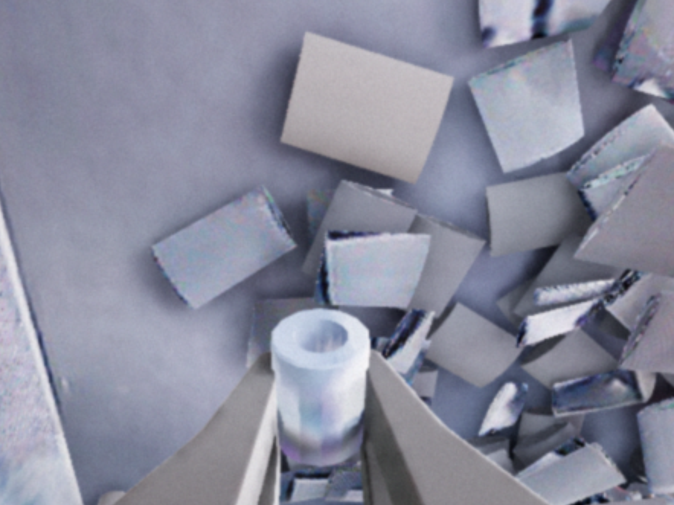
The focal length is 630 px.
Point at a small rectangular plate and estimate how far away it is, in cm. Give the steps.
Pixel: (574, 395)
Endpoints: (552, 399), (655, 381)
Apparent size = √((655 - 552)² + (399 - 381)²) = 105 px
Physical size ≈ 2.9 cm
Distance = focal length × physical size / apparent size = 630 × 2.9 / 105 = 17.4 cm
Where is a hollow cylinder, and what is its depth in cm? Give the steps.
Pixel: (322, 348)
Endpoints: (320, 308), (320, 466)
Apparent size = 466 - 308 = 158 px
Physical size ≈ 2.6 cm
Distance = focal length × physical size / apparent size = 630 × 2.6 / 158 = 10.4 cm
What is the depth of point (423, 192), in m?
0.16
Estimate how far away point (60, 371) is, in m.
0.18
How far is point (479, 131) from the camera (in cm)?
14.8
